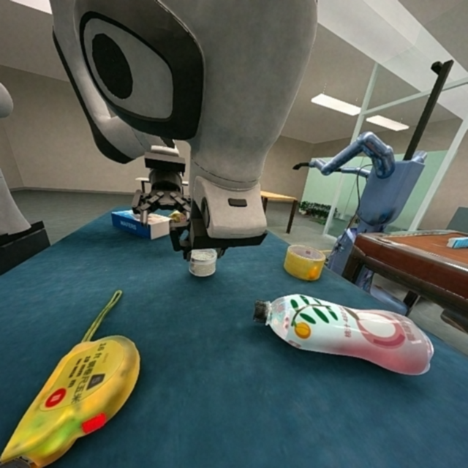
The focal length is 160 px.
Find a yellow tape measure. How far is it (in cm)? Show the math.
Location: (100, 383)
Edge pixels: (52, 373), (109, 419)
Size in the image = √((109 − 52)² + (419 − 373)²) = 73 px
True size ≈ 6.4 cm
Depth = focal length × true size / size in the image = 160 × 6.4 / 73 = 14.0 cm
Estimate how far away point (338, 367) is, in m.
0.201
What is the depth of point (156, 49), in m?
0.098
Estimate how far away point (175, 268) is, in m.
0.370
